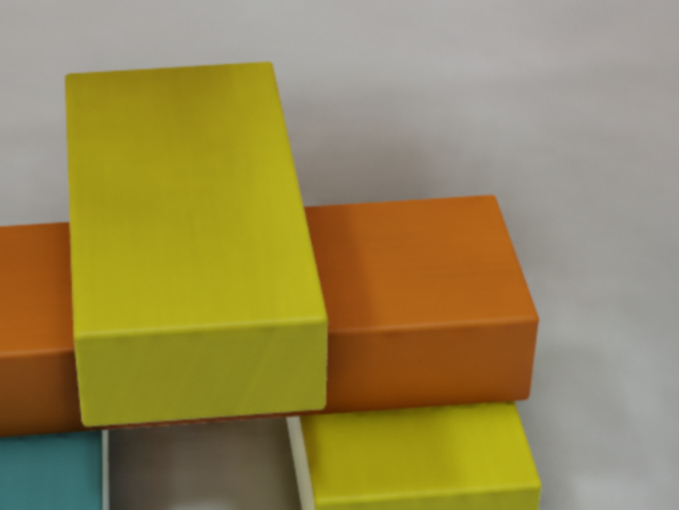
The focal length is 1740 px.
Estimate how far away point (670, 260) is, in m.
0.280
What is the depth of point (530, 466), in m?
0.223
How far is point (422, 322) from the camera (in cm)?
22.3
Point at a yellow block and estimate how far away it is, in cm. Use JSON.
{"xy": [221, 224], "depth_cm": 21.5}
